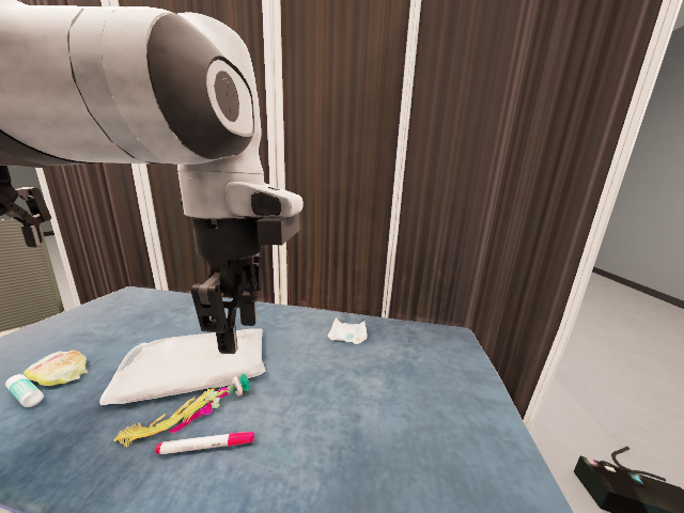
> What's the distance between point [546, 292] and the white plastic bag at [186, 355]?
~92.6 centimetres
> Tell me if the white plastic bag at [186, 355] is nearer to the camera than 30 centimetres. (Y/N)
N
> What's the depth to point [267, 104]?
Somewhere near 86.5 centimetres.
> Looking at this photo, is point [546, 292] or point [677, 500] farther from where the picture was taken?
It's point [677, 500].
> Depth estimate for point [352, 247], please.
It's 104.6 centimetres away.
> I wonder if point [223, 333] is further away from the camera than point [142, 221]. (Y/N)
N
